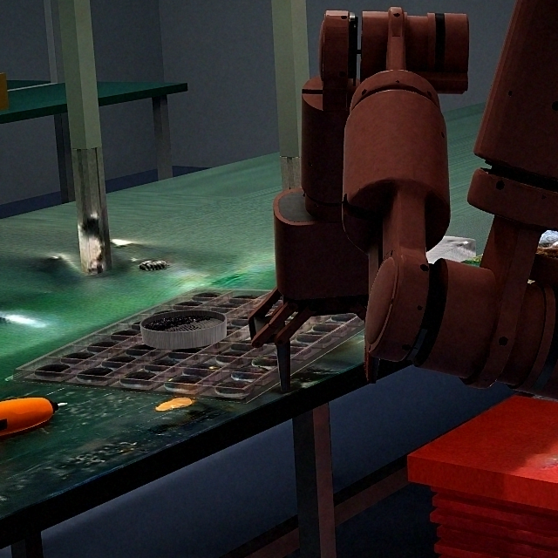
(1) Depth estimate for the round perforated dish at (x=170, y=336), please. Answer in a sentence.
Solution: The camera is 1.88 m from the round perforated dish at (x=170, y=336).
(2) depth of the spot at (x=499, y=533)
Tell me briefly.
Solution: 2.20 m, roughly.
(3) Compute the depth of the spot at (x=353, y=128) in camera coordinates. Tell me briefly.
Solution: Close to 0.98 m.
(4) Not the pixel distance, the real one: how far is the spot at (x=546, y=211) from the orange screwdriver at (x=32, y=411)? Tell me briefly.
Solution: About 0.92 m.
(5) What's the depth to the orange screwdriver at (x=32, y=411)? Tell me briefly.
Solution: Maybe 1.65 m.
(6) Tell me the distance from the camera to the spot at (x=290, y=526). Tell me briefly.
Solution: 2.72 m or so.
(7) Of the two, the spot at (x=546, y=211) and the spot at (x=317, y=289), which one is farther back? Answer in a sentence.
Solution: The spot at (x=317, y=289) is the more distant one.
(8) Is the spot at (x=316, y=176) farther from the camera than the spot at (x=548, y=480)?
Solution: No
